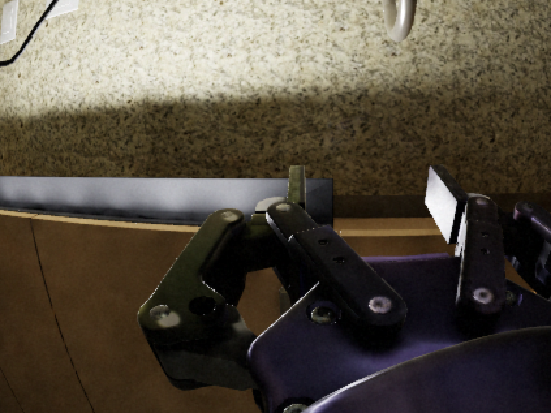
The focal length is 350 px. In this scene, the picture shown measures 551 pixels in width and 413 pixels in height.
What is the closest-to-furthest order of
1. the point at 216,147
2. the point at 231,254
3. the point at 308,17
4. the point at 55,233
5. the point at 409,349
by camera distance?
the point at 409,349 → the point at 231,254 → the point at 55,233 → the point at 308,17 → the point at 216,147

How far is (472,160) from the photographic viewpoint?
58.4 centimetres

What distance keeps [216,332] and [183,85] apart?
2.092 feet

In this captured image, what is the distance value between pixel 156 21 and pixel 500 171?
0.743 meters

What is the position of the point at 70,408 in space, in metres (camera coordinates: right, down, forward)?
(-0.393, 0.392, 0.524)

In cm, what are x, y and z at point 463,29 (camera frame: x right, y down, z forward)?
(34.1, -31.9, 52.1)

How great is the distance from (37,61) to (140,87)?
13.21 inches

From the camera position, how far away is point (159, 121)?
26.23 inches

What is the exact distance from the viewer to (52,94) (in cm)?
69.6

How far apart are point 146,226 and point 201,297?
331 millimetres

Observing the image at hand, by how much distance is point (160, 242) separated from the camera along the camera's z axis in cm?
37.9

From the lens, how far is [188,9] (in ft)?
1.958

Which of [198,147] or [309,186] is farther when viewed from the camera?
[198,147]

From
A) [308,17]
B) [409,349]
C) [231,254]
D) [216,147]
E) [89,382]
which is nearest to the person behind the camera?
[409,349]

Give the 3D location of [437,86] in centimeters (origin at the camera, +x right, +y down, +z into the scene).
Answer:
(28.9, -21.2, 56.0)

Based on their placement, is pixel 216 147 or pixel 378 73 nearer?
pixel 378 73

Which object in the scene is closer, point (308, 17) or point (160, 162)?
point (308, 17)

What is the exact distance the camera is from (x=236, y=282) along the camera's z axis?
117 mm

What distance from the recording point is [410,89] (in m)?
0.570

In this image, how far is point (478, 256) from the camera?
0.085 meters

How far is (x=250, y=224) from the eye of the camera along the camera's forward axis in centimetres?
12.5

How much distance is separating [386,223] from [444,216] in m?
0.509

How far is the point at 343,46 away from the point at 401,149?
0.704 feet
